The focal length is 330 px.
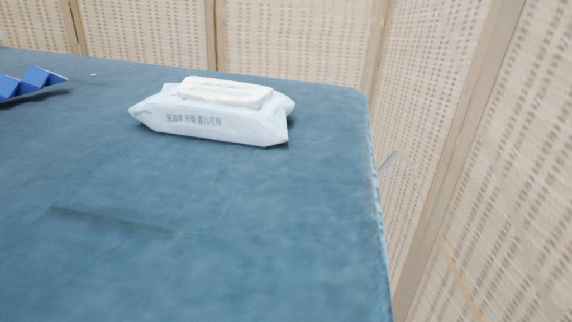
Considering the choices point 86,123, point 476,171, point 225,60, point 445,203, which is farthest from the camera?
point 225,60

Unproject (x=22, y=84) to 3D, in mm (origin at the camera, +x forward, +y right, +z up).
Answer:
(456, -364, 105)

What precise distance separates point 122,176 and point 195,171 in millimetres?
69

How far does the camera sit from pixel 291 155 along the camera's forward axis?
383mm

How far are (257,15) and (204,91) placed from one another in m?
0.640

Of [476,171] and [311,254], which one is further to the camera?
[476,171]

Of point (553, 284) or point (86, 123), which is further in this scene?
point (553, 284)

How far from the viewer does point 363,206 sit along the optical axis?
306 mm

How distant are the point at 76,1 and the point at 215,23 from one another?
470mm

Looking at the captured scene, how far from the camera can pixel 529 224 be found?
475 millimetres

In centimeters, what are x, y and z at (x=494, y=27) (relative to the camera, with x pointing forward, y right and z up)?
(48.8, 30.7, 19.7)

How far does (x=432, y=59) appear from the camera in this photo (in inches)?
26.73

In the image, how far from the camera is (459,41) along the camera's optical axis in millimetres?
582

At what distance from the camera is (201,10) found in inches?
38.05

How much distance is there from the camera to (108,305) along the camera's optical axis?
19.9 centimetres

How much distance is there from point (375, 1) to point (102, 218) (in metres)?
0.917

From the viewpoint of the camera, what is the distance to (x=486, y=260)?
54.8cm
